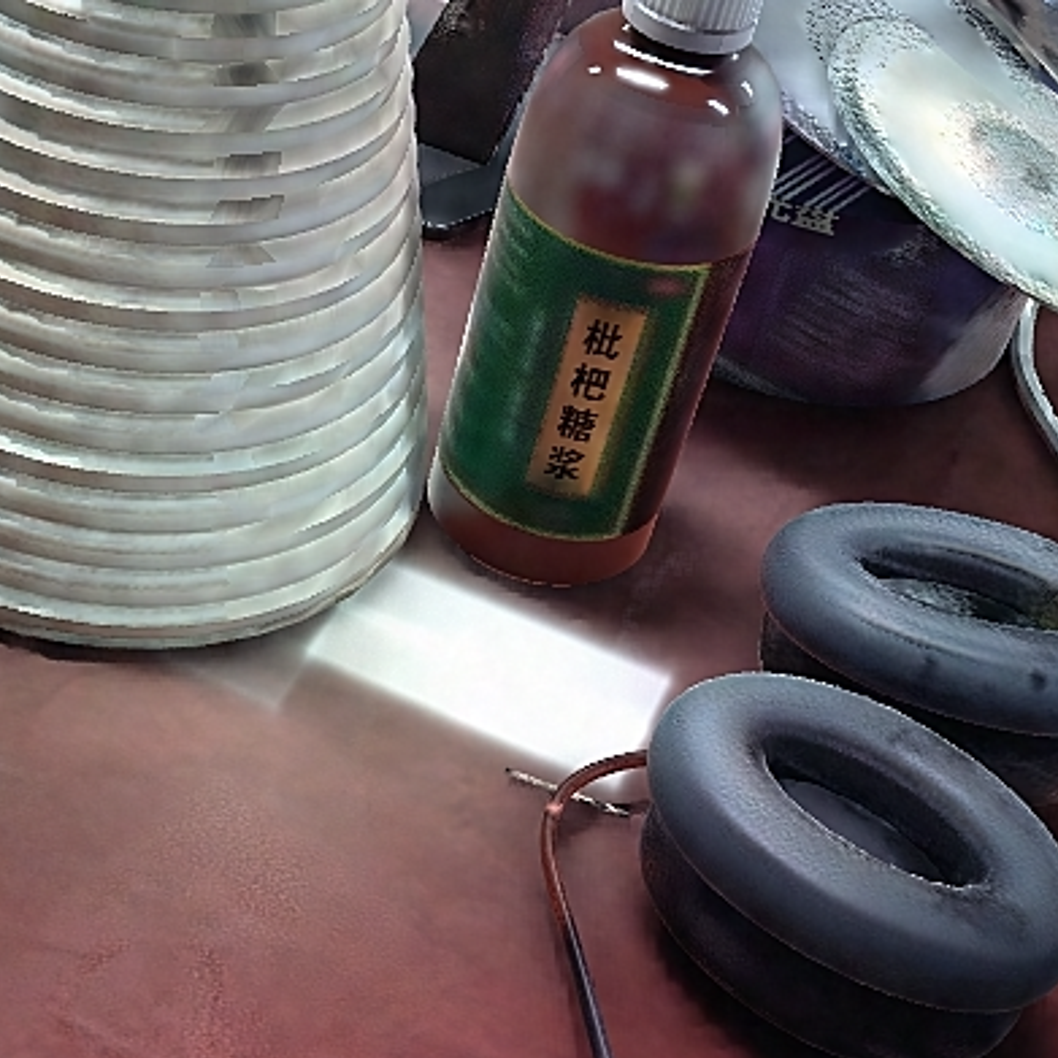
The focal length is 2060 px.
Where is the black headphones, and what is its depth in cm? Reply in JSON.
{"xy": [910, 685], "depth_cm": 46.0}
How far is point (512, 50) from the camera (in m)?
0.638
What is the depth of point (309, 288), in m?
0.451
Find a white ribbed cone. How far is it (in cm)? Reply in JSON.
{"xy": [17, 374], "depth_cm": 44.7}
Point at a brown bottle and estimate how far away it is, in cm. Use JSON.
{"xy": [545, 488], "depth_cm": 50.7}
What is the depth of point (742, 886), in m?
0.409
